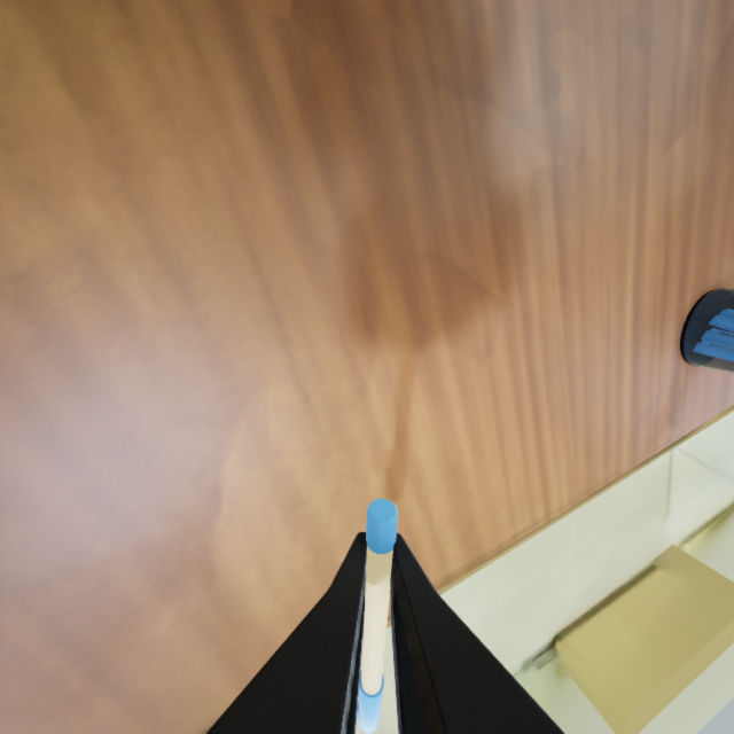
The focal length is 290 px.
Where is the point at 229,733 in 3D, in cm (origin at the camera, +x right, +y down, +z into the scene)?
(-1.7, 4.6, 3.6)

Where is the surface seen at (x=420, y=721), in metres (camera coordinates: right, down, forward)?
(0.012, 0.083, 0.067)

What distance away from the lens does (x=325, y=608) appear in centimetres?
6.0

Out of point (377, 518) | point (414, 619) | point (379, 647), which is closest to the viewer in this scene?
point (414, 619)

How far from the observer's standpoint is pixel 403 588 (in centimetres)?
7.0

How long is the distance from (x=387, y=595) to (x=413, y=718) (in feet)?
0.107

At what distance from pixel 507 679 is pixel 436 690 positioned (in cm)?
1.2

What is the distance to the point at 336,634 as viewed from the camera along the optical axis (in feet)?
0.174

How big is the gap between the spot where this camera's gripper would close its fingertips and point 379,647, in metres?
0.044

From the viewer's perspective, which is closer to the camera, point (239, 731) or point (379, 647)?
point (239, 731)

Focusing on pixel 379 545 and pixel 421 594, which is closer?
pixel 421 594

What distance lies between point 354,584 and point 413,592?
14 millimetres

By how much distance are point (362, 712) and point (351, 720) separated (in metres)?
0.098

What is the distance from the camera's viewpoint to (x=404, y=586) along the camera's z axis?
69 mm

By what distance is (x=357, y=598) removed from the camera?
0.209ft

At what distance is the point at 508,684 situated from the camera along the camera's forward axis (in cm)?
4.5

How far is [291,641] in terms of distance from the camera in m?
0.051

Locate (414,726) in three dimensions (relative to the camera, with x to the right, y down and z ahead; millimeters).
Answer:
(11, 83, 67)

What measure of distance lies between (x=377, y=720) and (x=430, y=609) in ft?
0.449

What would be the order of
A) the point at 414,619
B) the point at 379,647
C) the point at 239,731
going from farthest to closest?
the point at 379,647 → the point at 414,619 → the point at 239,731

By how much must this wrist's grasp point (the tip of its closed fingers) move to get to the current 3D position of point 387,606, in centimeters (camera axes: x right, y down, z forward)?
(0.3, 2.2, 0.1)

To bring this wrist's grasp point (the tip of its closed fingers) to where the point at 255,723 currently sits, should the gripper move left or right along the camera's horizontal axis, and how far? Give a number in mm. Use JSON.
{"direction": "left", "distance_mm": 19}

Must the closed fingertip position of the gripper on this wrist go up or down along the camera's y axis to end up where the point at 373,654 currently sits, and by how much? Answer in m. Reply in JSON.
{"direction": "down", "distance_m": 0.048}

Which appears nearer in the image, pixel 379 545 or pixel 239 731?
pixel 239 731

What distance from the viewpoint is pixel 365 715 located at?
0.130 metres

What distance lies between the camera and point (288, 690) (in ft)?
0.138
